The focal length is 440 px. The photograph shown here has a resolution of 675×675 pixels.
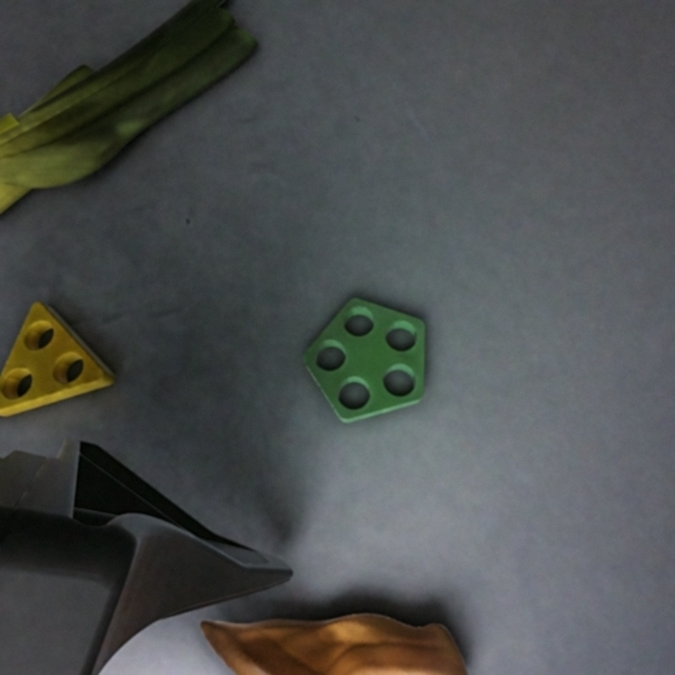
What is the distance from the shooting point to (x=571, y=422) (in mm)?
170

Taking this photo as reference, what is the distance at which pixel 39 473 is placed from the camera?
0.062 meters

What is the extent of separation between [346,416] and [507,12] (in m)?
0.243

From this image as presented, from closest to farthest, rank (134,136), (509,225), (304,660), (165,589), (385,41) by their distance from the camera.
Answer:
(165,589)
(304,660)
(509,225)
(134,136)
(385,41)

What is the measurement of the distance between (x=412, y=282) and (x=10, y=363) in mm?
175

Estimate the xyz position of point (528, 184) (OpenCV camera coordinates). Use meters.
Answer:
(0.091, -0.073, 0.206)

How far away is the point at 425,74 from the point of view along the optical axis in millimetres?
233

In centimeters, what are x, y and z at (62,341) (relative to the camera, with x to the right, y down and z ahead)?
(-11.7, 0.2, 18.5)

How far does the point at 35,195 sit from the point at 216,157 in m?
0.094

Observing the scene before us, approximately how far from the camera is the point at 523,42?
9.27 inches

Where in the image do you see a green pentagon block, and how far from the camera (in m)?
[359,361], 0.175 m

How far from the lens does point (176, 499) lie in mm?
170

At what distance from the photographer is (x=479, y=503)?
163 millimetres

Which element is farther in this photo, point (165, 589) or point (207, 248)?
point (207, 248)

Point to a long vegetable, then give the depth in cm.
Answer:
(80, 141), 20.9 cm

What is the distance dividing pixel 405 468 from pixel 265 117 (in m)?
0.189

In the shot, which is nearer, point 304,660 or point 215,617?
point 304,660

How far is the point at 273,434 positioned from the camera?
176mm

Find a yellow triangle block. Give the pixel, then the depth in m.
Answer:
[50, 360], 0.183 m

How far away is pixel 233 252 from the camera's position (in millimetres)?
204
